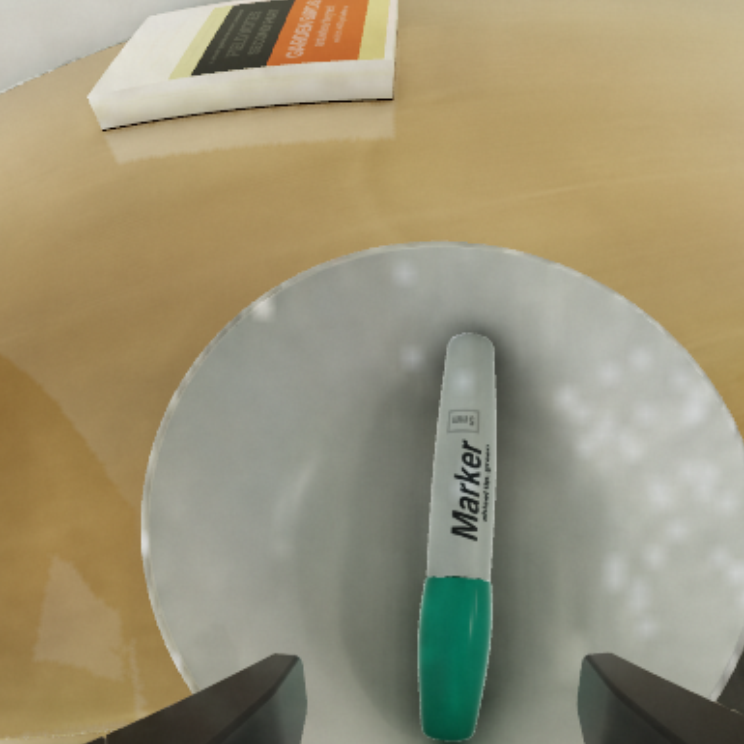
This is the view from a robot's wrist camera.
Gripper-to-book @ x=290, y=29 alignment offset, please. Tell me briefly. Answer: Shift it 10.2 centimetres left and 28.0 centimetres up.
What is the lateral distance, with direction, from the gripper tips to the marker @ x=472, y=416? Tell me briefly. Answer: 1.1 centimetres right to line up with the marker @ x=472, y=416.
Where does the marker @ x=472, y=416 lie vertically with respect to the gripper's line of approach, according to the wrist camera? Tell me briefly. Answer: Estimate: 3.0 centimetres up.
So is pixel x=20, y=393 left of the fingers, or right of them? Tell me briefly. Answer: Pretty sure it's left.
Side offset from my fingertips to pixel x=455, y=710? Tell me briefly. Answer: Just about 0.4 centimetres right.
If we only count the gripper's forward direction, how far is pixel x=455, y=710 from the fingertips? Tell me briefly. Answer: About 6.4 centimetres.
remaining end effector advance to the book? Tell me briefly. Answer: Still 25.9 centimetres.
